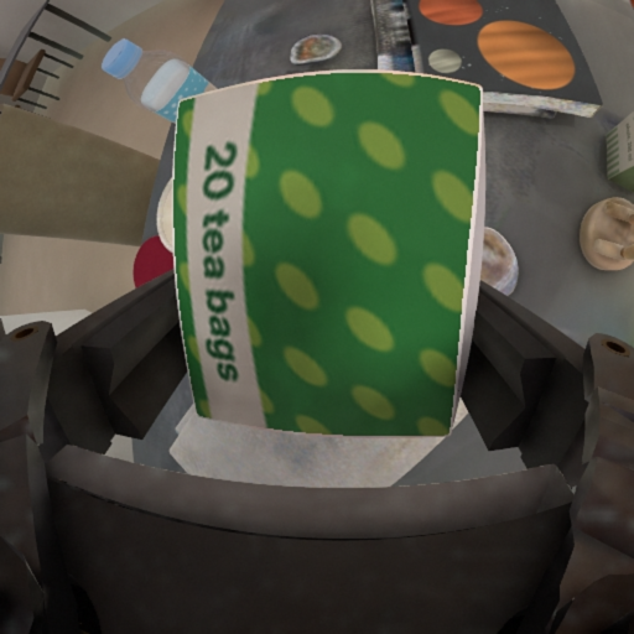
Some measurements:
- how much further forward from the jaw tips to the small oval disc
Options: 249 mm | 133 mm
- 249 mm
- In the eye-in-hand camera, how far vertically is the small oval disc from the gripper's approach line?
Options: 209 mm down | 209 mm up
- 209 mm up
